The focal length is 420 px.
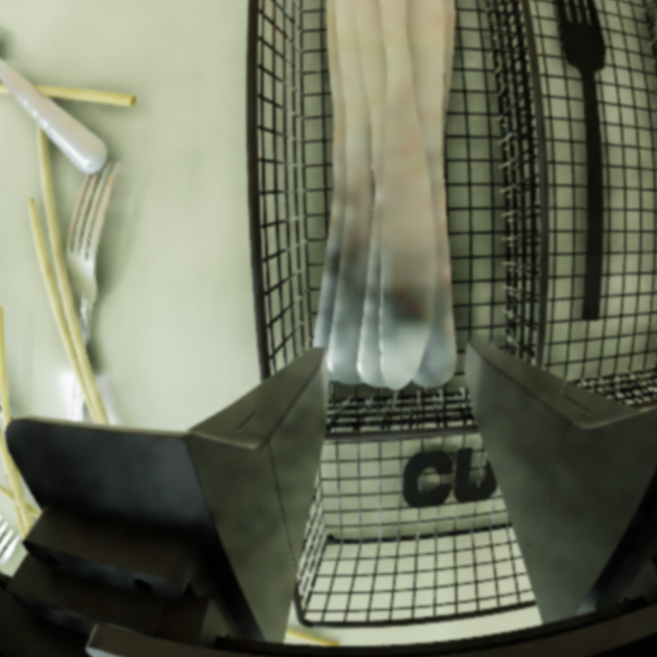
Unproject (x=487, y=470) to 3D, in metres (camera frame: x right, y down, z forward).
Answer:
(0.072, 0.067, 0.179)

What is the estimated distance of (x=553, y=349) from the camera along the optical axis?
0.169 meters

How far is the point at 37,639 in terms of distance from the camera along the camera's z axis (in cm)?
3.6

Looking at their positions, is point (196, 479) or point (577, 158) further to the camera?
point (577, 158)

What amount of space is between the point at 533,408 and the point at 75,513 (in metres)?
0.075

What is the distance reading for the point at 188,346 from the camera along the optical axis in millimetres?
177

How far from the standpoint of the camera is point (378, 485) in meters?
0.185

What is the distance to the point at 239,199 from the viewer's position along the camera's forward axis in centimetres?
16.1

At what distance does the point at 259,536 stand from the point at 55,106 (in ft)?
0.628

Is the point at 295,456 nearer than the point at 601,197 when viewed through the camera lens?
Yes

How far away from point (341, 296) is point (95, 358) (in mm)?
122

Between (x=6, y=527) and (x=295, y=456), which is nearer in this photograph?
(x=295, y=456)

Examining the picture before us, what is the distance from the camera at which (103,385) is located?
0.608 ft

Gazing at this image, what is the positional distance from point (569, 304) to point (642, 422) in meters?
0.142

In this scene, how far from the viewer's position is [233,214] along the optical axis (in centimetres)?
16.3

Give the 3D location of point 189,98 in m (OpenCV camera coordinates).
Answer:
(-0.059, -0.094, 0.152)

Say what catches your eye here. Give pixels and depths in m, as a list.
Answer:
- silver knife [361, 194]: 0.147 m

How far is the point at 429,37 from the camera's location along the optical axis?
0.433 feet
